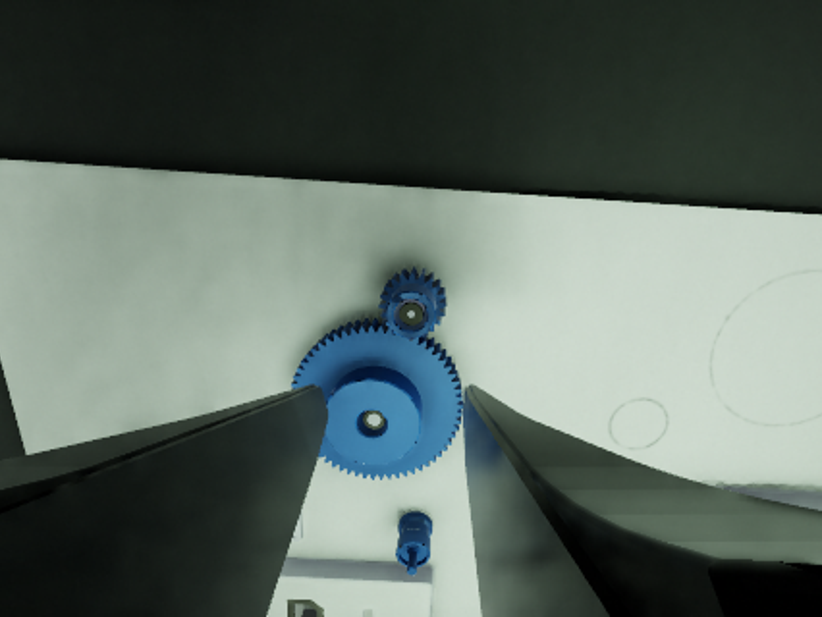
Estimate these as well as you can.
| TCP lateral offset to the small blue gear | Right: 0.4 centimetres |
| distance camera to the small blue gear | 13.1 centimetres |
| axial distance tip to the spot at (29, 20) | 9.0 centimetres |
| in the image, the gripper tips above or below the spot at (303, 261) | Below |
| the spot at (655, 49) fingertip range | 13.3 centimetres |
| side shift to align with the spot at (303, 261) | Left: 3.6 centimetres |
